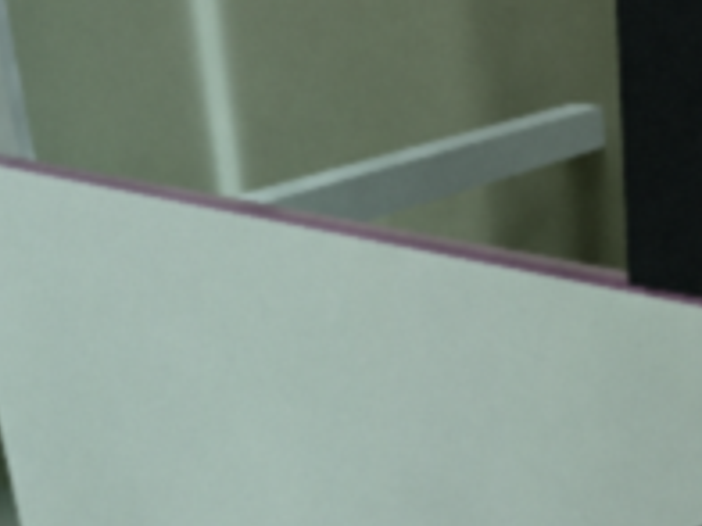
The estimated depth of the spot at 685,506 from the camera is 71.4 centimetres.
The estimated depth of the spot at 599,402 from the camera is 74.3 centimetres.
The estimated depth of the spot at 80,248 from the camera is 115.1 centimetres.
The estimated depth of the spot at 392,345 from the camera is 87.2 centimetres.
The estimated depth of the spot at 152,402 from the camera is 113.0 centimetres.
